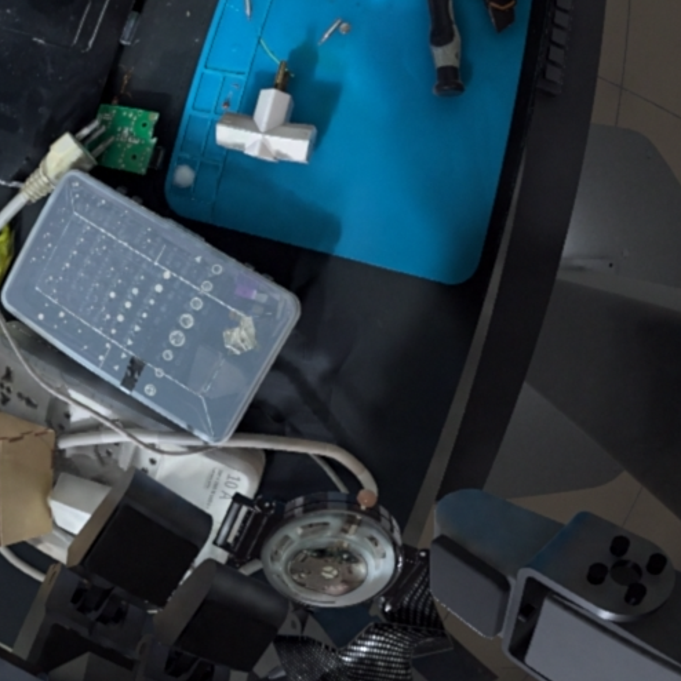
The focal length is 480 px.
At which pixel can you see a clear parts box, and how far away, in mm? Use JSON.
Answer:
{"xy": [127, 305], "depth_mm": 231}

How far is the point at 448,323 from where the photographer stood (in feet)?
0.960

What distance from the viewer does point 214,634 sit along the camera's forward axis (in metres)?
0.097

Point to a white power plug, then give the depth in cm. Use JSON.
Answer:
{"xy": [73, 150], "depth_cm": 22.4}

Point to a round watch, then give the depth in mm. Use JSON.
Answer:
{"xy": [306, 541], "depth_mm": 102}

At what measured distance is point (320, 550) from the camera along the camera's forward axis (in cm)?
10.2

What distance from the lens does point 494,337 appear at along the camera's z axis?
40.5 cm

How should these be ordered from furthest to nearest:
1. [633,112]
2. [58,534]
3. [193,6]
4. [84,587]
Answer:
[633,112], [58,534], [193,6], [84,587]

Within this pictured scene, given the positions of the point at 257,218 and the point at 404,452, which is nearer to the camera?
the point at 257,218

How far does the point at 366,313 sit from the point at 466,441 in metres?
0.204

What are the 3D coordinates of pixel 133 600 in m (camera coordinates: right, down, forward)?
(-0.048, 0.063, 0.095)

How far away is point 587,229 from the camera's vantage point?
1.934ft

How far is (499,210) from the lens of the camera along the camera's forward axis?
0.276 metres

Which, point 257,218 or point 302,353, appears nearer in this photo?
point 257,218

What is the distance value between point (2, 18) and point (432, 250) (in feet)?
0.989

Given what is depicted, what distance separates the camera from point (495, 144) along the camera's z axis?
26.4cm

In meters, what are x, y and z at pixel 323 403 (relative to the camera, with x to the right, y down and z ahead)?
(-0.011, 0.040, 0.304)

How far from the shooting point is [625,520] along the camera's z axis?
120.9cm

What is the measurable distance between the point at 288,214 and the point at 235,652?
9.07 inches
